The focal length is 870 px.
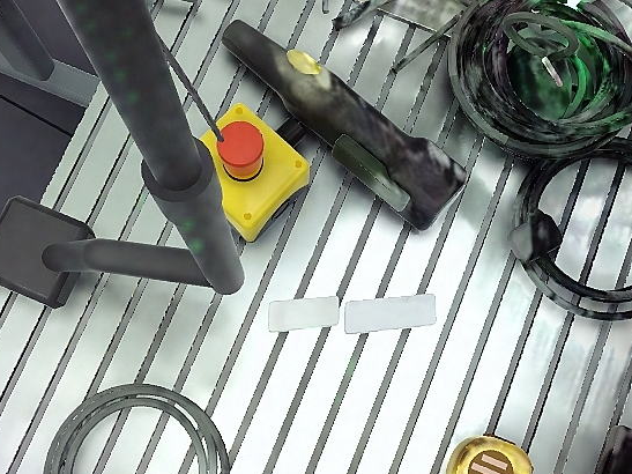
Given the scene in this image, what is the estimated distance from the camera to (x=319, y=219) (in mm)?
715

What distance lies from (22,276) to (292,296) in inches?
8.25

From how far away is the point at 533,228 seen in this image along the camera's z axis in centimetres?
69.5

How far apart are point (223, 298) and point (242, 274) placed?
0.177 meters

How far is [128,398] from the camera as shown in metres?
0.682

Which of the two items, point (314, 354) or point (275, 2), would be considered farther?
point (275, 2)

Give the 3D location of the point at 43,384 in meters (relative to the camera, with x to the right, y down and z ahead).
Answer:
(-0.213, 0.115, 0.677)

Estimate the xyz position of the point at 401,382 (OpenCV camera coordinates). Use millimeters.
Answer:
(68, 115, 688)

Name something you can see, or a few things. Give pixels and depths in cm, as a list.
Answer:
- coiled cables (565, 149): 70.3 cm

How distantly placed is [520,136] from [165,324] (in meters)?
0.327

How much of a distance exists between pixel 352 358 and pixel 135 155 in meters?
0.245

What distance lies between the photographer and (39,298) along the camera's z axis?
0.664 meters

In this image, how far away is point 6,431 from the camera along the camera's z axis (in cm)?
66.8

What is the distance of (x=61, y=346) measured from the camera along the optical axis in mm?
684

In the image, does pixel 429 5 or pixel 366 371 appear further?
pixel 429 5

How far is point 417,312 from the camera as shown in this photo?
68.3 centimetres

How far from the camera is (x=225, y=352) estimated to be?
2.257ft
